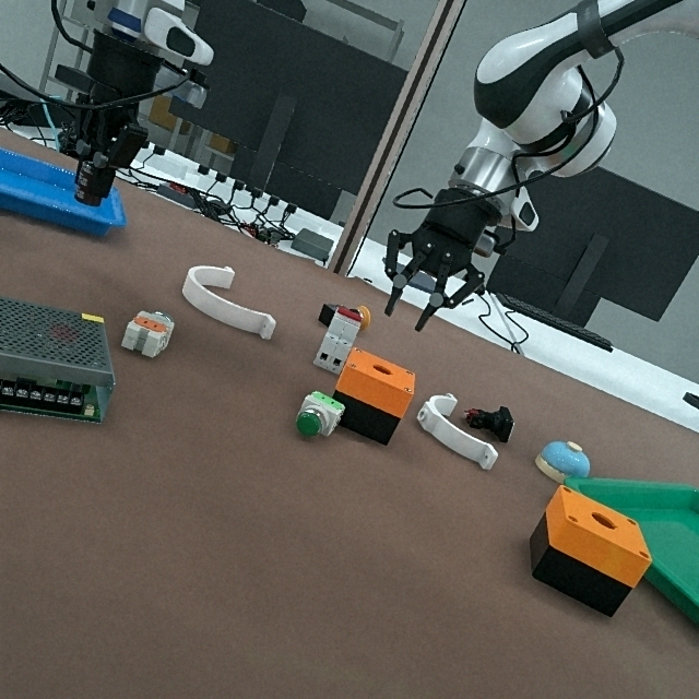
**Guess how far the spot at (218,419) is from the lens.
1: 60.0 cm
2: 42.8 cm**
1

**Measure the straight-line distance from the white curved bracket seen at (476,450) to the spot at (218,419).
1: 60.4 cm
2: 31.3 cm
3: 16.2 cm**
2

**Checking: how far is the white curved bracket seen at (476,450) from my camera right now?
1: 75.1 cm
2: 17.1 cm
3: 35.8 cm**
1

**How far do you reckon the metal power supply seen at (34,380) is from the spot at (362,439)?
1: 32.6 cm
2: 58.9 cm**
1

